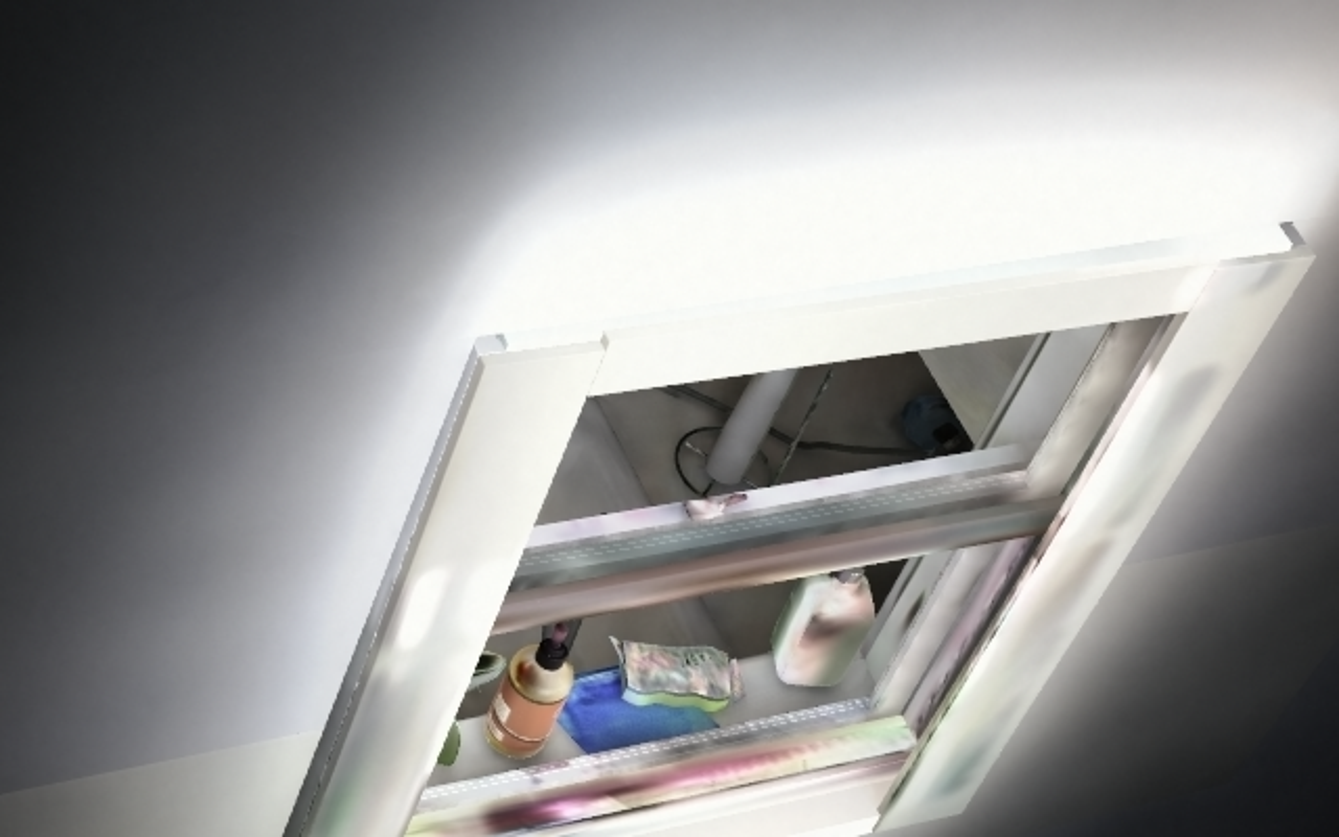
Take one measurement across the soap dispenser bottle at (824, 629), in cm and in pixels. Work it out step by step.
Real size ≈ 8.9 cm
Opposite edges: (783, 609), (859, 647)
Size in pixels = sqrt((859 - 783)^2 + (647 - 609)^2) = 85 px
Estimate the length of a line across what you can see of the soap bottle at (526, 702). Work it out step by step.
Real size ≈ 6.6 cm
Opposite edges: (497, 688), (558, 717)
Size in pixels = sqrt((558 - 497)^2 + (717 - 688)^2) = 68 px
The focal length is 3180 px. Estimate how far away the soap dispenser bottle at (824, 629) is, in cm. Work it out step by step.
Depth = focal length * real size / size in pixels = 3180 * 8.9 / 85 = 333.0 cm
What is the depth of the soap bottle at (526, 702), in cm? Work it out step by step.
Depth = focal length * real size / size in pixels = 3180 * 6.6 / 68 = 308.6 cm
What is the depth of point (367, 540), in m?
2.509
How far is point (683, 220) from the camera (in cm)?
234.8
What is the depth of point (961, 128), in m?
2.409
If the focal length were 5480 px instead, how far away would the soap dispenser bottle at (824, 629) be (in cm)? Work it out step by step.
Depth = focal length * real size / size in pixels = 5480 * 8.9 / 85 = 573.8 cm
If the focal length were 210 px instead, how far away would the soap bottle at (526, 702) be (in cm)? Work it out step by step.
Depth = focal length * real size / size in pixels = 210 * 6.6 / 68 = 20.4 cm
